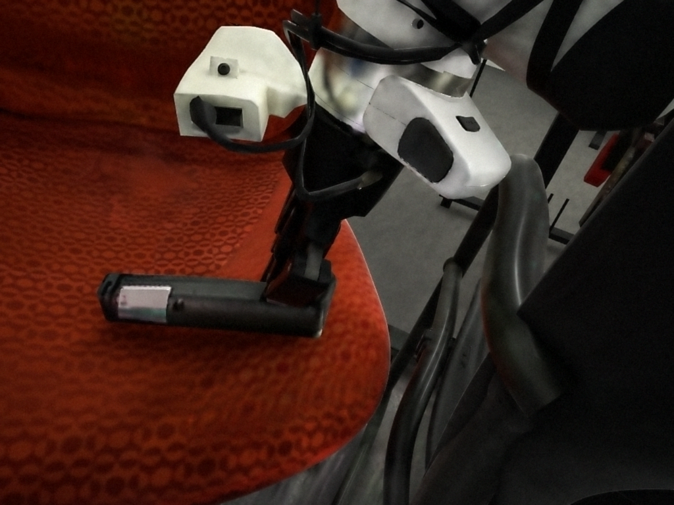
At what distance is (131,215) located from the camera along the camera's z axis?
541 millimetres

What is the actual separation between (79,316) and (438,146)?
33.2 cm

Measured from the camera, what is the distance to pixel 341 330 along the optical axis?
418 millimetres

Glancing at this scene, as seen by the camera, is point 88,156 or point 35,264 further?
point 88,156

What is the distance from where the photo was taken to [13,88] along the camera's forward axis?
0.53 meters

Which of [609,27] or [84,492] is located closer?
[609,27]

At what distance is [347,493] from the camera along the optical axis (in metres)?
0.78

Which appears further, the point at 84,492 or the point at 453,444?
the point at 84,492

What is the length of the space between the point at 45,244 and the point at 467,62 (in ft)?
1.40

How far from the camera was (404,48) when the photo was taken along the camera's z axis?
0.21 m

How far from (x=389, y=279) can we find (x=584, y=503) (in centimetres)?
112.1

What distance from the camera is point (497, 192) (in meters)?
0.49

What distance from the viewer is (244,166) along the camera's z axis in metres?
0.66

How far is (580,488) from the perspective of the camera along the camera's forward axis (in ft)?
0.66

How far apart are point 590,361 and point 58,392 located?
1.121ft

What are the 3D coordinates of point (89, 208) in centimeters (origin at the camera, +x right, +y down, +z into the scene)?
(-28.9, -5.1, 52.6)

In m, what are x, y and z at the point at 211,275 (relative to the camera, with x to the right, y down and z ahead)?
(-0.130, 0.023, 0.465)
